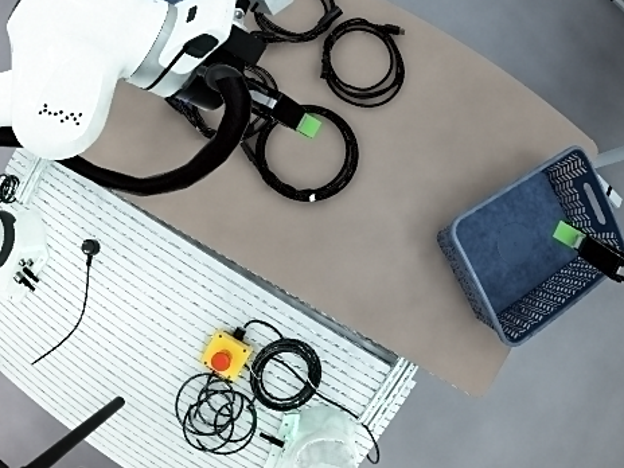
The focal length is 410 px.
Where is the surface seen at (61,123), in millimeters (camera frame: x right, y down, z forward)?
(-207, -99, 292)

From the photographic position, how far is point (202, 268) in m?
0.814

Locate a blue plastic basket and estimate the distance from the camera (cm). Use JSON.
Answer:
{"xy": [490, 264], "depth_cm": 69.5}

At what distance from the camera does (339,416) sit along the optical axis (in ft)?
2.549

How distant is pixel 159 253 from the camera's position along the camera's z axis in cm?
81.5

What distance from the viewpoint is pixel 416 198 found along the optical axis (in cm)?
70.3

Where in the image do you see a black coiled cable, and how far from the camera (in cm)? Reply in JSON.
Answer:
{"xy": [265, 34], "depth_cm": 68.6}

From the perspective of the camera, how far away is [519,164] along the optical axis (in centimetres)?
71.4

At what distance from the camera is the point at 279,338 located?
0.807 m

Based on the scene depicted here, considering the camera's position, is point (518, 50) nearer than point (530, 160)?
No

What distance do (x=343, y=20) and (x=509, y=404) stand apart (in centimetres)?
165.6

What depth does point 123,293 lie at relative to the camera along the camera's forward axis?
0.806 m

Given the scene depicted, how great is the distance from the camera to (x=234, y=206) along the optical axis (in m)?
0.693

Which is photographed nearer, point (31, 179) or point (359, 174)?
point (359, 174)

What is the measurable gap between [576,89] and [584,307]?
1069 mm

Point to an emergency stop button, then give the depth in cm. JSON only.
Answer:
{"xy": [222, 357], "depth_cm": 70.3}

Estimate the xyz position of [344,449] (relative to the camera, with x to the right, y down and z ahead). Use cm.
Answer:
(5.9, 37.0, 63.8)

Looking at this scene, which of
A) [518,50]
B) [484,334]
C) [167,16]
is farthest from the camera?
[518,50]

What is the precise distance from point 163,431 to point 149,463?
9.7 centimetres

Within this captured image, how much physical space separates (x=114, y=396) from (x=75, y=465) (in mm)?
1229
